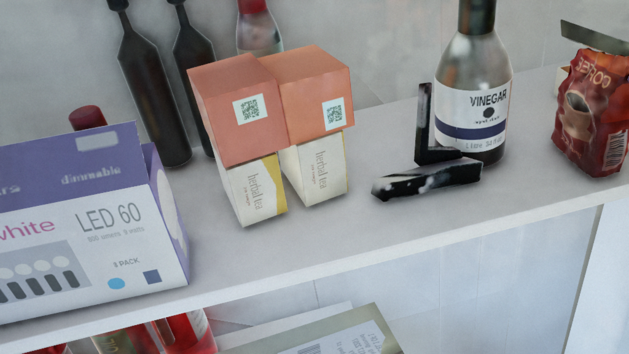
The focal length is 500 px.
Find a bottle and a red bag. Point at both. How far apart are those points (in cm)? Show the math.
Bottle: pixel (473, 50), depth: about 52.6 cm
Red bag: pixel (600, 135), depth: about 51.9 cm
Offset in the image plane: about 15.8 cm
Depth offset = 52.6 - 51.9 = 0.7 cm
Straight-line distance = sqrt(offset in the image plane^2 + depth offset^2) = sqrt(15.8^2 + 0.7^2) = 15.8 cm
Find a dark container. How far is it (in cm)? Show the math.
Pixel: (164, 131)
Opposite edges: (128, 87), (166, 74)
Span in the image = sqrt((166 - 128)^2 + (87 - 74)^2) = 40 px
Real span: about 4.9 cm
Distance = focal length * real span / span in the image = 500 * 4.9 / 40 = 61.2 cm
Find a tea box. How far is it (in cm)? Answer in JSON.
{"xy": [308, 169], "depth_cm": 55.4}
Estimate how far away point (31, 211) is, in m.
0.431
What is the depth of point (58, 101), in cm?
66.0
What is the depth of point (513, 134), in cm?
64.7
